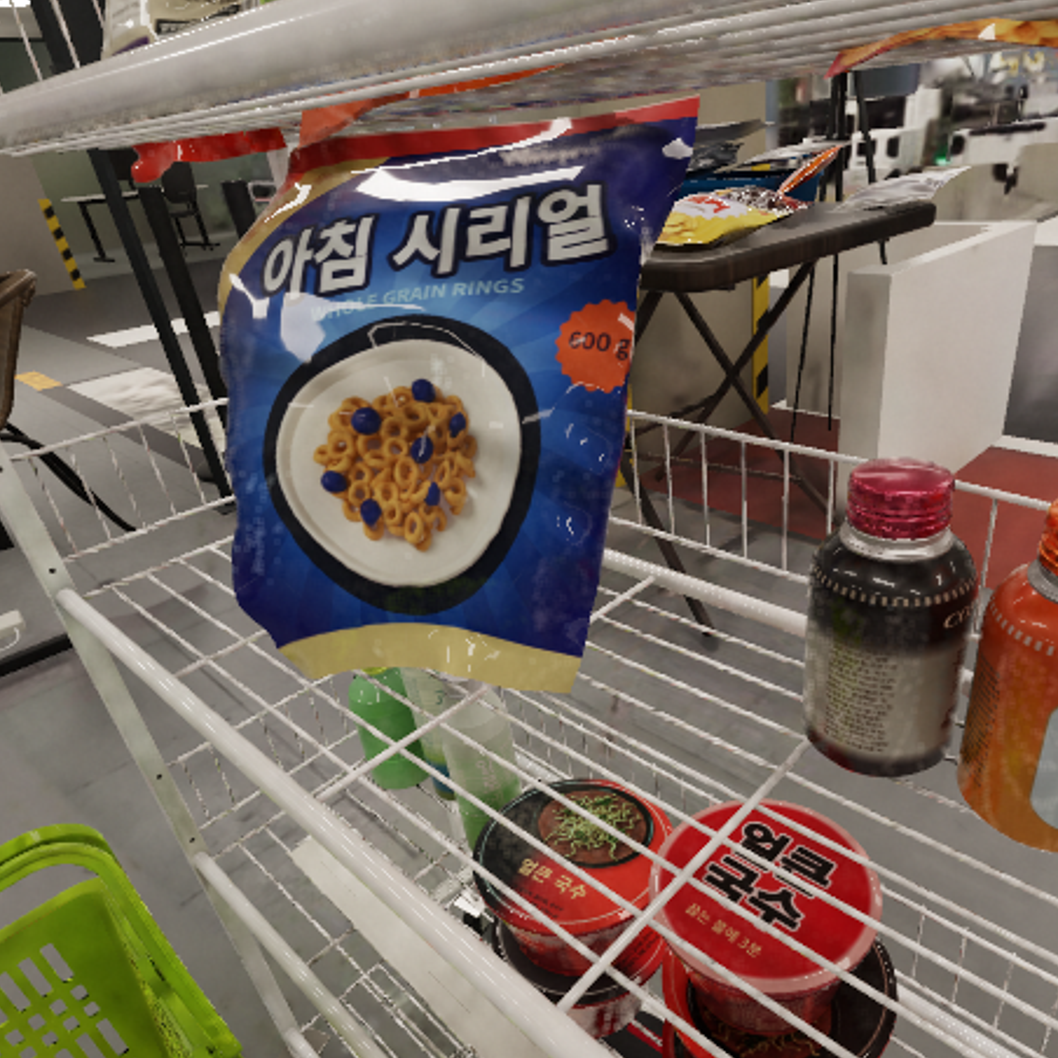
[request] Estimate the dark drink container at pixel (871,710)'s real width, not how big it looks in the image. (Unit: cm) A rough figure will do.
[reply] 6 cm
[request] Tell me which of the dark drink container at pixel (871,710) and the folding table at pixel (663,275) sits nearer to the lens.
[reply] the dark drink container
